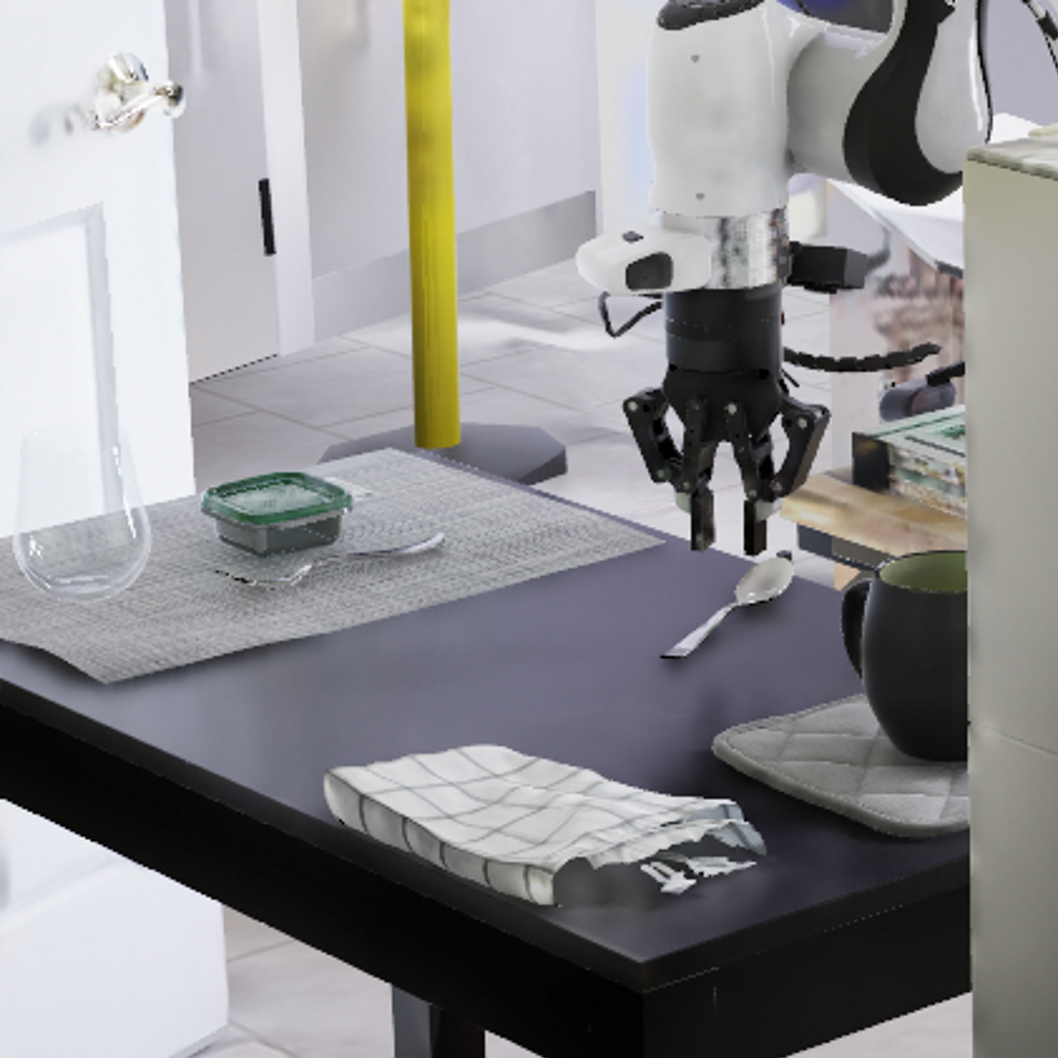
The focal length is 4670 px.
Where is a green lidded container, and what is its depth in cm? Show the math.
Position in the image: (239, 536)
Opposite edges: (216, 531), (341, 531)
Apparent size = 341 - 216 = 125 px
Actual size: about 8.6 cm
Depth = focal length * actual size / apparent size = 4670 * 8.6 / 125 = 321.3 cm
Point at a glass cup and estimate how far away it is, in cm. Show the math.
Position in the image: (74, 541)
Opposite edges: (81, 425), (81, 602)
Apparent size = 602 - 425 = 177 px
Actual size: about 12.2 cm
Depth = focal length * actual size / apparent size = 4670 * 12.2 / 177 = 321.9 cm
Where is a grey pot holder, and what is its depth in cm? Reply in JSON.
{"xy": [800, 762], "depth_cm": 274.5}
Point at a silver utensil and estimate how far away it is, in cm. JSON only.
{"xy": [755, 589], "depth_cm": 308.2}
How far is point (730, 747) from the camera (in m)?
2.77
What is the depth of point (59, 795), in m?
2.96
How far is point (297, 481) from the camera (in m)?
3.24
